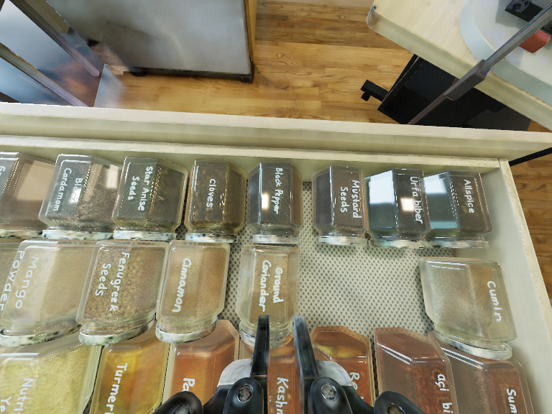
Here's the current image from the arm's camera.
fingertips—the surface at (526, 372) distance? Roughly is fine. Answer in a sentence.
The distance separating the surface at (526, 372) from the fingertips is 31 centimetres.
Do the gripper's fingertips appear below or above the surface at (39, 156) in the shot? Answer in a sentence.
In the shot, the gripper's fingertips are below the surface at (39, 156).
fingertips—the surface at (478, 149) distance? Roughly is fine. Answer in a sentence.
The distance separating the surface at (478, 149) from the fingertips is 30 centimetres.
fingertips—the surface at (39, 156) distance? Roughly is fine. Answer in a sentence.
The distance separating the surface at (39, 156) from the fingertips is 35 centimetres.
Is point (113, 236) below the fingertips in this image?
No.
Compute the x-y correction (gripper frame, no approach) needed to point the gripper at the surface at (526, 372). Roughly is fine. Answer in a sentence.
Aligning the claw with the surface at (526, 372) in the gripper's frame takes 27 centimetres to the right and 11 centimetres down.
